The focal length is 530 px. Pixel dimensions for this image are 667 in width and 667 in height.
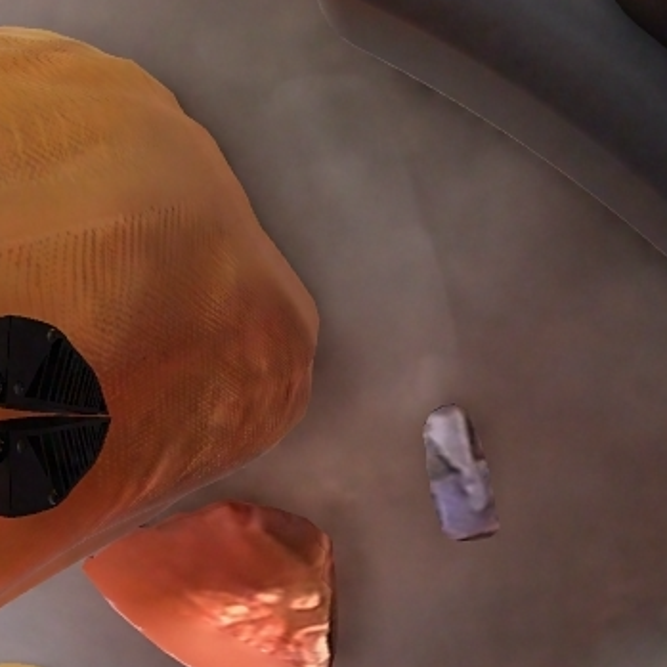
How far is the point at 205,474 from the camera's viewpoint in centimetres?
29.2

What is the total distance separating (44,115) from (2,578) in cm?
20.7

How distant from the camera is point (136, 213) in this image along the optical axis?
0.854ft

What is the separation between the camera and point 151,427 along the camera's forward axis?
9.44 inches

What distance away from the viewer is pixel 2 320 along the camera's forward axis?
0.363 ft

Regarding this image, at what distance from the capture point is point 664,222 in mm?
292

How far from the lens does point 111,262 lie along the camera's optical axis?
0.228 metres

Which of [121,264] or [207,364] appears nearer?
[121,264]

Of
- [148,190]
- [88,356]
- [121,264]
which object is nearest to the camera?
[88,356]

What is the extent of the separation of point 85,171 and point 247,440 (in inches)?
7.27

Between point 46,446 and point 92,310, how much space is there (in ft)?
0.301

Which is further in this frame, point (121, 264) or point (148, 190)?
point (148, 190)

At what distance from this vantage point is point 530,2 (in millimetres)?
197

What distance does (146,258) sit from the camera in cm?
26.0

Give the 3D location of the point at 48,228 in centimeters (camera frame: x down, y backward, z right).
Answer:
(-4.4, -19.0, -11.4)

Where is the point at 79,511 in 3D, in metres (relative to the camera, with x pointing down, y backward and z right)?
(0.074, -0.195, -0.106)

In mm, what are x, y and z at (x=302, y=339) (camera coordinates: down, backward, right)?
(4, -407, -24)

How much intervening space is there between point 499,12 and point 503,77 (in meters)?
0.043

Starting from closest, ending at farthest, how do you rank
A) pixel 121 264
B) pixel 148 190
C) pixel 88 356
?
1. pixel 88 356
2. pixel 121 264
3. pixel 148 190

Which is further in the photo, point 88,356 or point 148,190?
point 148,190

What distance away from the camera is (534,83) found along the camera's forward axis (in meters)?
0.232

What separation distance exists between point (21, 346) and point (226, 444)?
186 mm

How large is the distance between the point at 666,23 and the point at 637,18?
16mm
